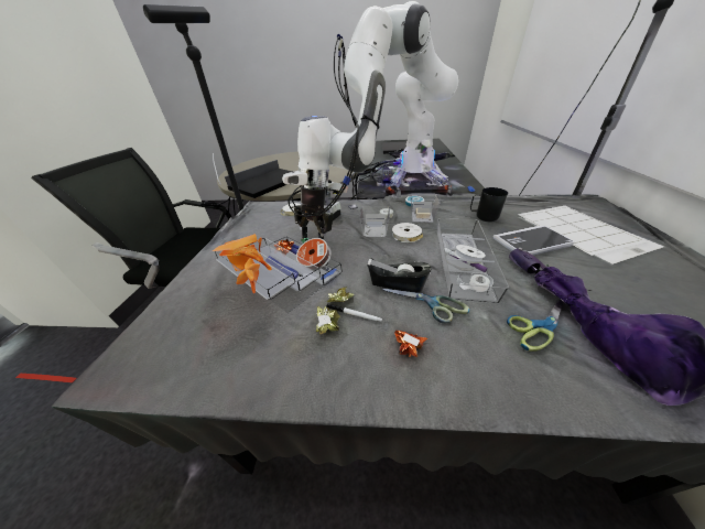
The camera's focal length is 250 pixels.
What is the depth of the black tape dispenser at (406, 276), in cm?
62.7
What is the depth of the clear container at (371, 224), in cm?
83.0
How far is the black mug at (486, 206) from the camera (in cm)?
90.7
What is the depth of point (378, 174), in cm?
134.7
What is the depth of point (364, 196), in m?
1.158
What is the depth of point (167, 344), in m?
0.559
